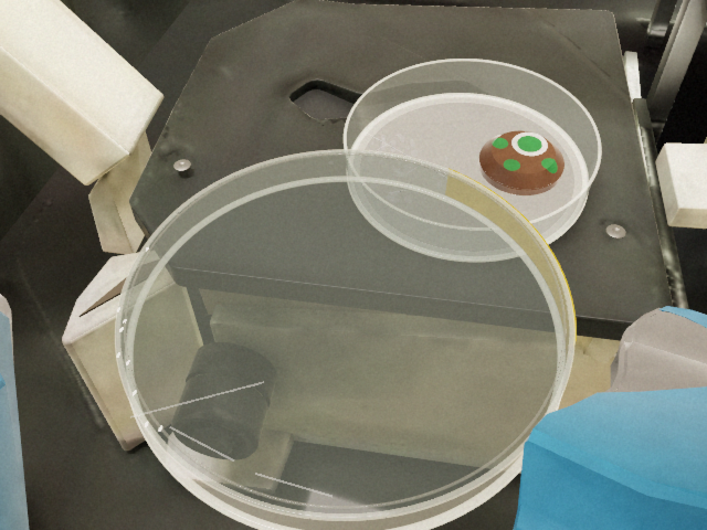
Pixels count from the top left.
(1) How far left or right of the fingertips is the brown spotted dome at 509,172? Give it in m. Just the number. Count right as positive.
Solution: +0.057
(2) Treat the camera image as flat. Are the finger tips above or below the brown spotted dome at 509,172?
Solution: below
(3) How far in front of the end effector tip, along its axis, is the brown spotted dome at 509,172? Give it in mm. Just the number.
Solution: 116
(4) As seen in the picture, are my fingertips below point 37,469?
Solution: no
